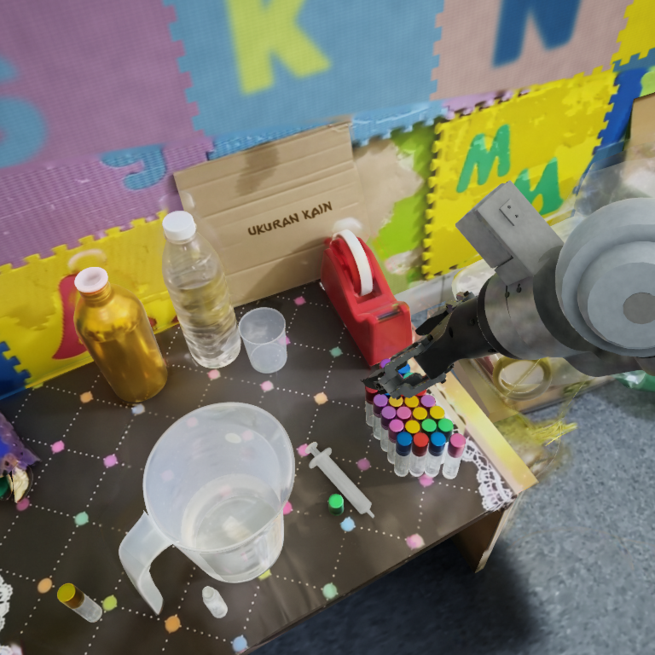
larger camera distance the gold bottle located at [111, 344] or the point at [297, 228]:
The point at [297, 228].
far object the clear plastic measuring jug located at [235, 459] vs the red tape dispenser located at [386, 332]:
The red tape dispenser.
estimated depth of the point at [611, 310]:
36.2 cm.
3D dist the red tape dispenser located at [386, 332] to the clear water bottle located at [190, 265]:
24.7 cm.
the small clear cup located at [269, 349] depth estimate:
76.6 cm.
